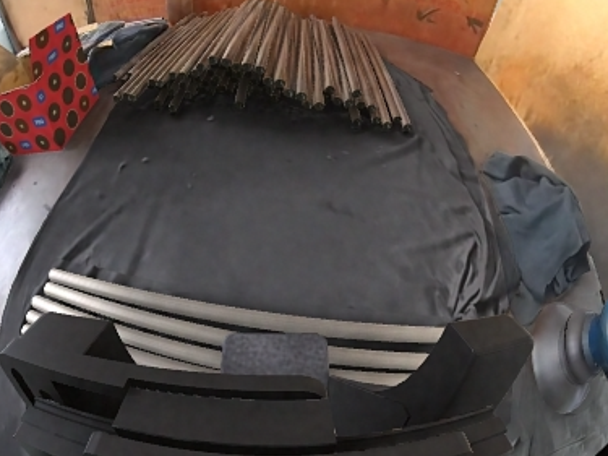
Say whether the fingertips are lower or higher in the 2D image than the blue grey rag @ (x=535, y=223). lower
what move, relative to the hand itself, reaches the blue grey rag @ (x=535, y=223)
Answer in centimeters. right: 28.9, up: 5.7, forward: 11.5
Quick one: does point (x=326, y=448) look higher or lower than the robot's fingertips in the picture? lower
